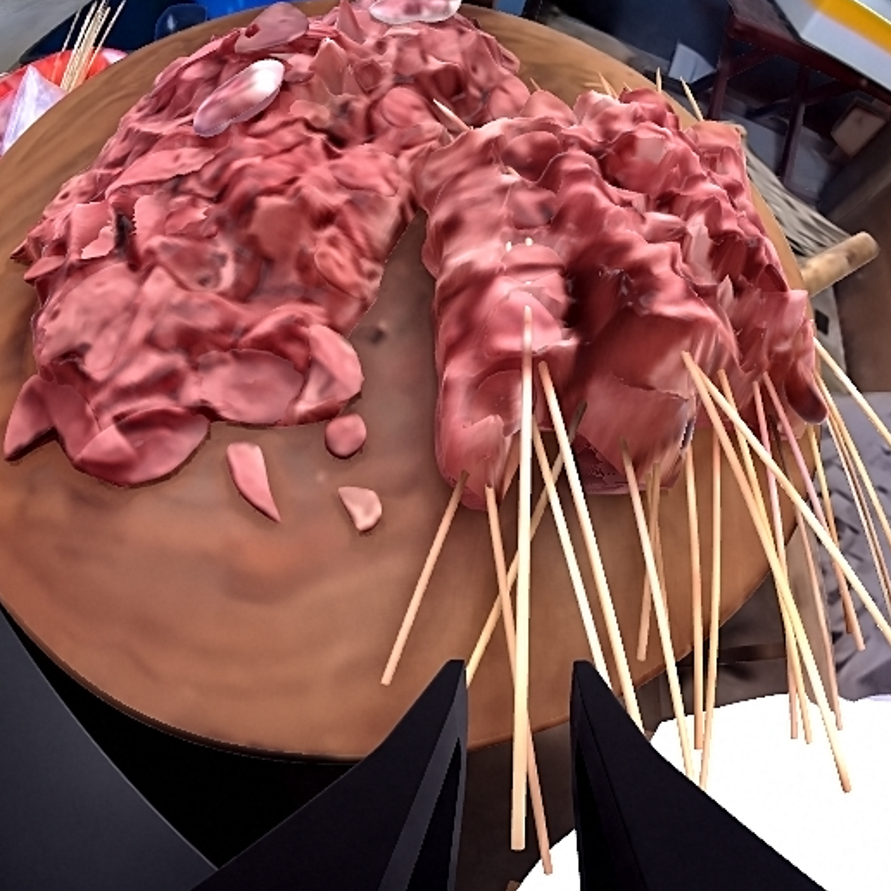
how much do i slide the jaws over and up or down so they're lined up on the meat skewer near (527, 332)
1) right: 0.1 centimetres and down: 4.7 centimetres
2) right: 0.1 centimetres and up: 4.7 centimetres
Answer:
2) right: 0.1 centimetres and up: 4.7 centimetres
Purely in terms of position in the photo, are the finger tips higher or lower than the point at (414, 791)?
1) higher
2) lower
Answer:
1) higher
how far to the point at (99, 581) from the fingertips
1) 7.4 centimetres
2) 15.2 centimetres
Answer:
2) 15.2 centimetres
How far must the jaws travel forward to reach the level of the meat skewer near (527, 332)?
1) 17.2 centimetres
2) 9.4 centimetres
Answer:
2) 9.4 centimetres
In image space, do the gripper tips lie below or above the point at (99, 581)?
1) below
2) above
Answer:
1) below
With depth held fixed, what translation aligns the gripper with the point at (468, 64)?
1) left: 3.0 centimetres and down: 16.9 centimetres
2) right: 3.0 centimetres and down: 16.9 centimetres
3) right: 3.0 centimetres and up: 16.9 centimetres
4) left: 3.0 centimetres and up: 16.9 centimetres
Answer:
4) left: 3.0 centimetres and up: 16.9 centimetres
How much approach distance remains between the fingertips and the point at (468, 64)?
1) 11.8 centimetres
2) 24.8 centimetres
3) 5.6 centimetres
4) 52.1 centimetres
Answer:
2) 24.8 centimetres
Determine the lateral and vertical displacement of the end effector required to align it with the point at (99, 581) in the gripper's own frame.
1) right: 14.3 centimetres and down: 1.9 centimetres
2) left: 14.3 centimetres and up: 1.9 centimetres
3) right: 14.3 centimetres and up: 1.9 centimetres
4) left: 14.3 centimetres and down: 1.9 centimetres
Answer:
4) left: 14.3 centimetres and down: 1.9 centimetres
